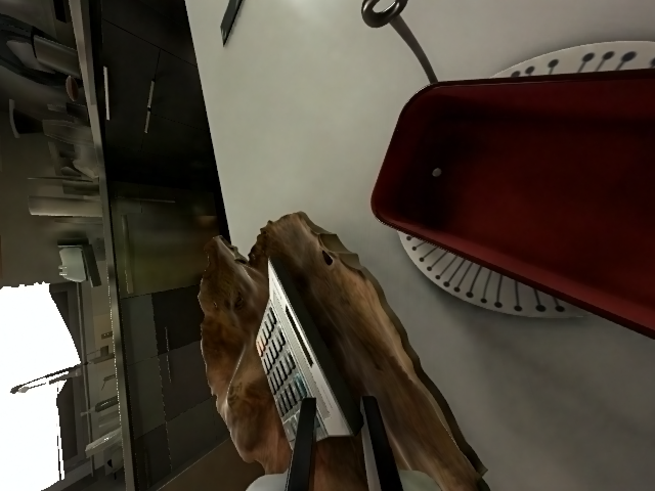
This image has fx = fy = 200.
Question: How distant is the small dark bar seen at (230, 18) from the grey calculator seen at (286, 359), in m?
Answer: 0.400 m

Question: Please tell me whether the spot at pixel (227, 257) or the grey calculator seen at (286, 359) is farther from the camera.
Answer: The spot at pixel (227, 257)

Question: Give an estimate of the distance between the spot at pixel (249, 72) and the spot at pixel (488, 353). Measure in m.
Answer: 0.341 m

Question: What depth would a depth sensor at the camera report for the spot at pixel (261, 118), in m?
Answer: 0.228 m

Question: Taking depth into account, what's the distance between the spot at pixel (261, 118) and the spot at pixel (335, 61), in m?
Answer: 0.109 m

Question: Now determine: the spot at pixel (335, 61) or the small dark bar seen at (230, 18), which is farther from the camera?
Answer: The small dark bar seen at (230, 18)

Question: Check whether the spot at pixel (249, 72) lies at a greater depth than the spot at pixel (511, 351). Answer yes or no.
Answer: Yes

